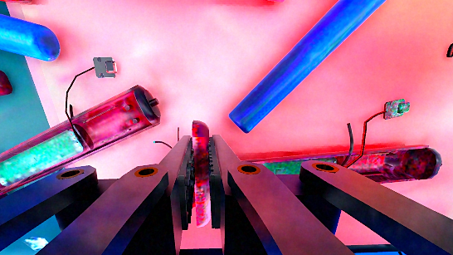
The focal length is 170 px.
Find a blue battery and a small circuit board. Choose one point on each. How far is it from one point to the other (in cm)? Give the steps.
Blue battery: at (353, 14), depth: about 11.5 cm
Small circuit board: at (397, 105), depth: about 15.6 cm
Difference in the image plane: about 9.4 cm
Depth difference = 15.6 - 11.5 = 4.1 cm
Straight-line distance = sqrt(difference in the image plane^2 + depth difference^2) = sqrt(9.4^2 + 4.1^2) = 10.3 cm
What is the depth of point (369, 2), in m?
0.113
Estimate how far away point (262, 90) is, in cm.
13.2
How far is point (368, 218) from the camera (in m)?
0.029
